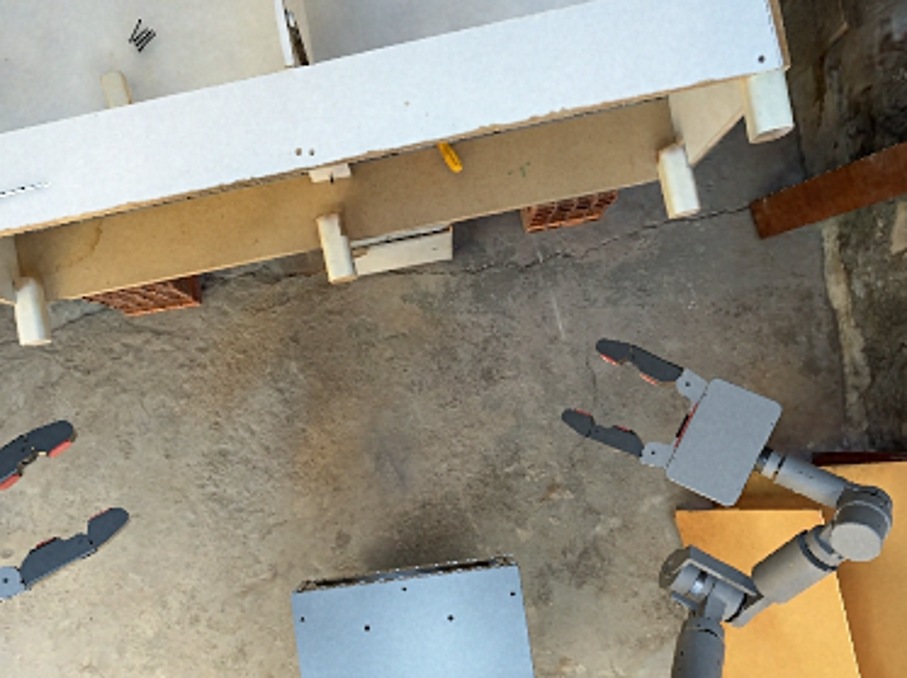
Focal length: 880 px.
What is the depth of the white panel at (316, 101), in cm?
122.2
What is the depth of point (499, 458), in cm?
238.3
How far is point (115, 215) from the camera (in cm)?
169.2
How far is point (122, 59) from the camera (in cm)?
172.0
